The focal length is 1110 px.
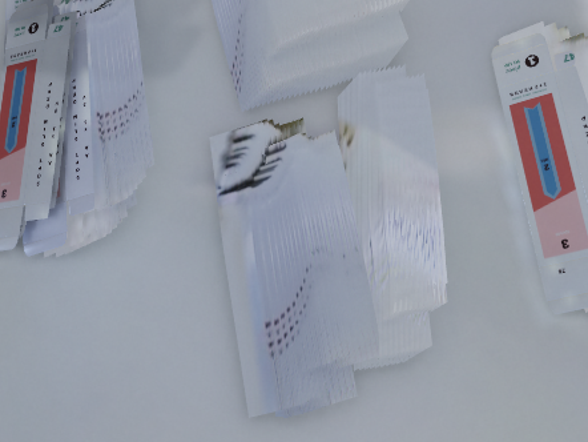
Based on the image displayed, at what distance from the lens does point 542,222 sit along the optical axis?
0.922 metres

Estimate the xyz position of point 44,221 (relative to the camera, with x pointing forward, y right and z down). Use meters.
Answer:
(0.927, -0.212, 0.001)

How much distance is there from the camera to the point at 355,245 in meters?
0.881

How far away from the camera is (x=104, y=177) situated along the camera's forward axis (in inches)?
36.21

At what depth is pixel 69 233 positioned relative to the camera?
92.2 cm

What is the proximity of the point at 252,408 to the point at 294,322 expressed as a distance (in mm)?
73

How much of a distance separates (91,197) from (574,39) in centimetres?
42.6

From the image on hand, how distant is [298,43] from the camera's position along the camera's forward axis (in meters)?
0.952

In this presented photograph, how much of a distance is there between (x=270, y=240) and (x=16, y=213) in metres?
0.221

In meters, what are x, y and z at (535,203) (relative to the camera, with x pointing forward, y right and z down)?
(0.929, 0.193, -0.015)

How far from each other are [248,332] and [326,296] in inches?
2.72

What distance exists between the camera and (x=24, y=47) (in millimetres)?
994

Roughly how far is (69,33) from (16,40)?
62 mm

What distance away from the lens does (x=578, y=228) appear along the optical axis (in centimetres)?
90.9

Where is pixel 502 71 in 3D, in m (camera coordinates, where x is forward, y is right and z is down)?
(0.976, 0.177, -0.129)

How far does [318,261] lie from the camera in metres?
0.876

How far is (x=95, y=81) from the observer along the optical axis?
95.6cm

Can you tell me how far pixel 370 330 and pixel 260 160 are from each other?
17.2 centimetres
